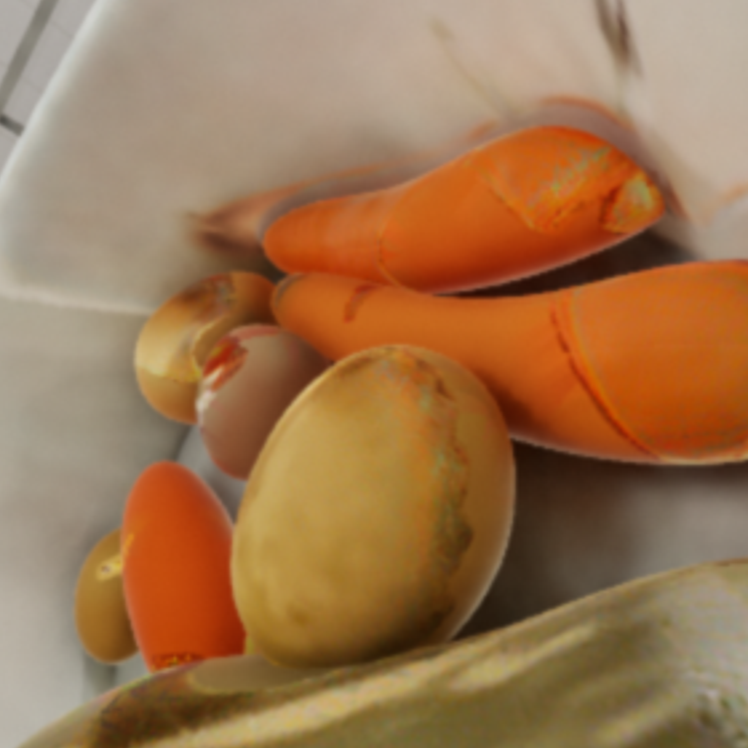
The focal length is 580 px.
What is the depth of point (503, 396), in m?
0.094
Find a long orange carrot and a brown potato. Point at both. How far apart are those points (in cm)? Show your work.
Long orange carrot: at (386, 236), depth ≈ 13.1 cm
Brown potato: at (351, 565), depth ≈ 7.2 cm
Difference in the image plane ≈ 6.2 cm
Depth difference = 13.1 - 7.2 = 5.9 cm
Distance = √(difference in the image plane² + depth difference²) = √(6.2² + 5.9²) = 8.6 cm
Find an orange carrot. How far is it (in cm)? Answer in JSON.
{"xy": [647, 375], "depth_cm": 7.3}
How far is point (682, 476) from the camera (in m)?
0.092
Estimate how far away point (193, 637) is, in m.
0.126
